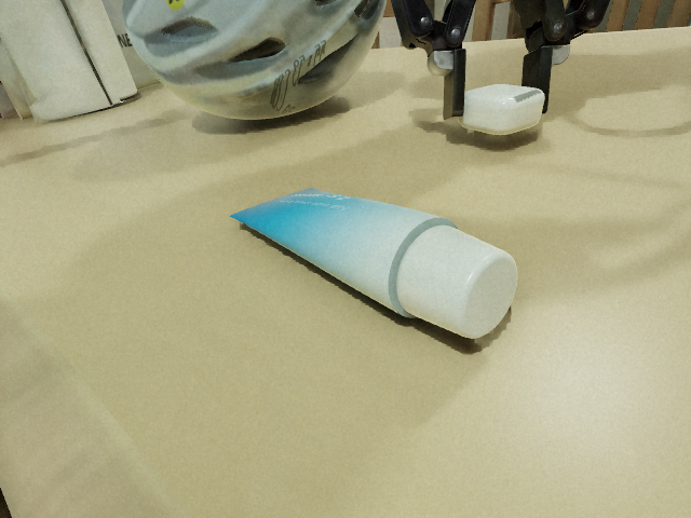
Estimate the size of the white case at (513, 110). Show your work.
Real span ≈ 4.4 cm
Endpoints: (464, 105), (541, 114)
Span in the image = √((541 − 464)² + (114 − 105)²) = 78 px
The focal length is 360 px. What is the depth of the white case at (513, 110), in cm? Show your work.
Depth = focal length × real span ÷ span in the image = 360 × 4.4 ÷ 78 = 20.3 cm
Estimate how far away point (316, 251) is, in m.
0.12
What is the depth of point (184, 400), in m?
0.10
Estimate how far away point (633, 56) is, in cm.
37.7
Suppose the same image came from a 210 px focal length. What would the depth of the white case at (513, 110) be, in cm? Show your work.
Depth = focal length × real span ÷ span in the image = 210 × 4.4 ÷ 78 = 11.8 cm
